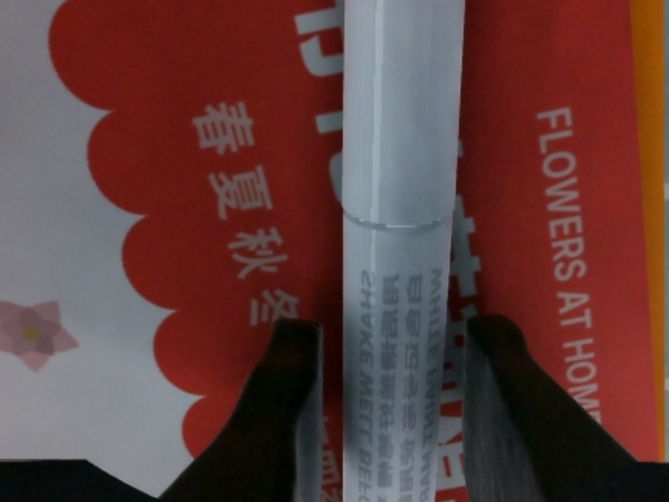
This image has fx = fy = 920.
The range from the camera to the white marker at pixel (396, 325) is 12 centimeters.
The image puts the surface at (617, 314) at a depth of 14 centimeters.
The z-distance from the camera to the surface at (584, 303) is 14 centimeters.
